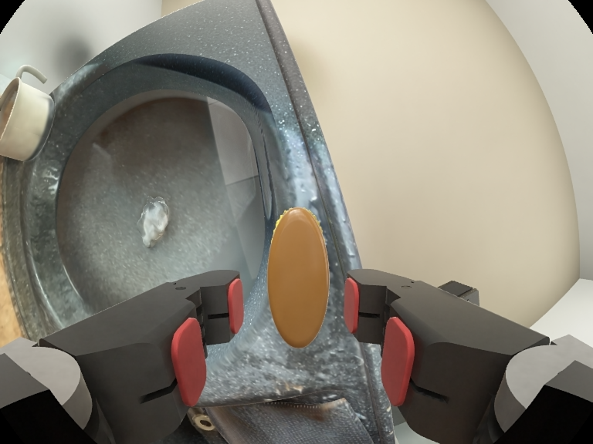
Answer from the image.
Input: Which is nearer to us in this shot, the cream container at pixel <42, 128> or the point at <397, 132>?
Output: the cream container at pixel <42, 128>
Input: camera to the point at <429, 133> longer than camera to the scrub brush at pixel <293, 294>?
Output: yes
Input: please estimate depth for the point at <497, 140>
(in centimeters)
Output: about 113.4 cm
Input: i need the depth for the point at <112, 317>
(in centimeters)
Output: about 6.5 cm
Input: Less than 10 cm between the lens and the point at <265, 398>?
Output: no
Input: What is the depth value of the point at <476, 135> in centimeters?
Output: about 113.4 cm
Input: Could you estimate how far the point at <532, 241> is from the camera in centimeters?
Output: about 112.6 cm
